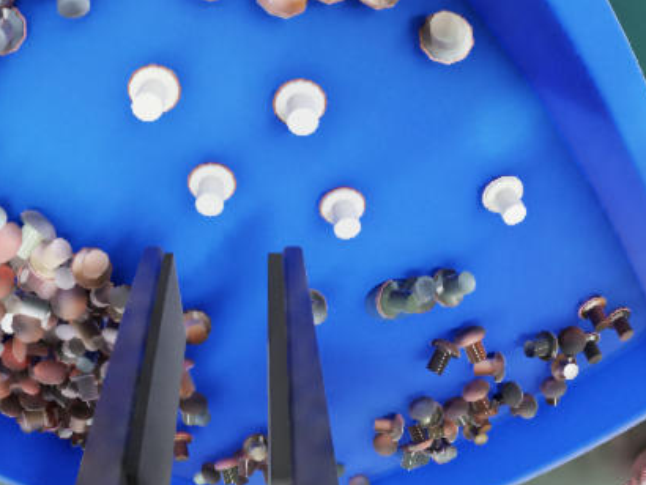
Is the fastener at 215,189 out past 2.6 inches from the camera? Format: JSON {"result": true}
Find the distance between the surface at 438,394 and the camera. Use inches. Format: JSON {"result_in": 8}
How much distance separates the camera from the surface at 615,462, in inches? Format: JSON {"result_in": 13}
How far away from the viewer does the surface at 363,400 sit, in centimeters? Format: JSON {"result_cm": 21}
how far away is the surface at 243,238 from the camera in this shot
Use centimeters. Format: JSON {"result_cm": 15}
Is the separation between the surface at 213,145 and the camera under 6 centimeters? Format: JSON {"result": false}
